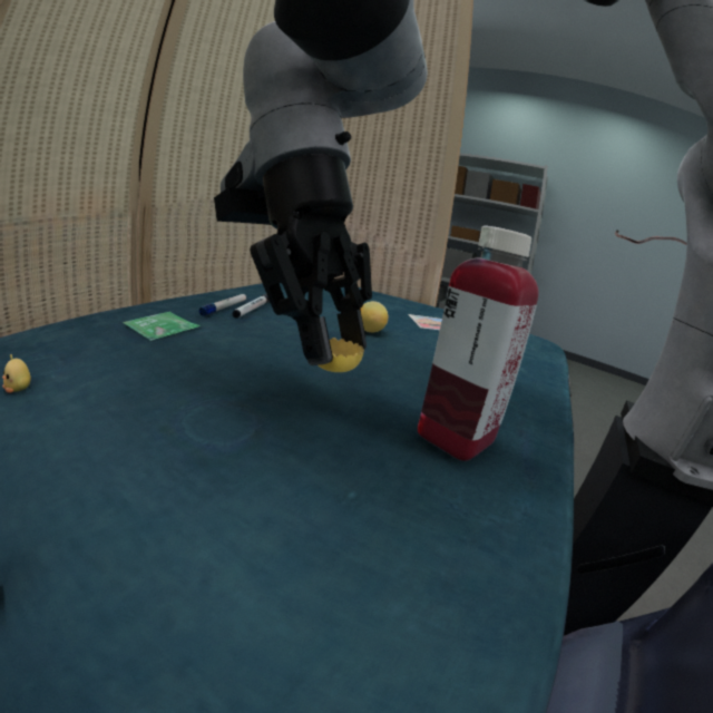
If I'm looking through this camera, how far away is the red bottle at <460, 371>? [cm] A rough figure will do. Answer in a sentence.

Judging by eye, the red bottle at <460, 371> is 26 cm from the camera.

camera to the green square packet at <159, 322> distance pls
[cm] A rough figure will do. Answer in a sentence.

The camera is separated from the green square packet at <159, 322> by 47 cm.

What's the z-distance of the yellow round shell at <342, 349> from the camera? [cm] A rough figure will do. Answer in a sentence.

From the lens, the yellow round shell at <342, 349> is about 33 cm away.

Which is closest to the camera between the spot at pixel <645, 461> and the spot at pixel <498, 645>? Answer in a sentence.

Comparing the spot at pixel <645, 461> and the spot at pixel <498, 645>, the smaller distance from the camera belongs to the spot at pixel <498, 645>.

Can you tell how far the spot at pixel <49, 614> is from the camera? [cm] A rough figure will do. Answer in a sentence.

From where the picture was taken, the spot at pixel <49, 614> is about 9 cm away.

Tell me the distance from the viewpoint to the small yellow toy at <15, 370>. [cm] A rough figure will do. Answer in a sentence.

Judging by eye, the small yellow toy at <15, 370> is 24 cm from the camera.

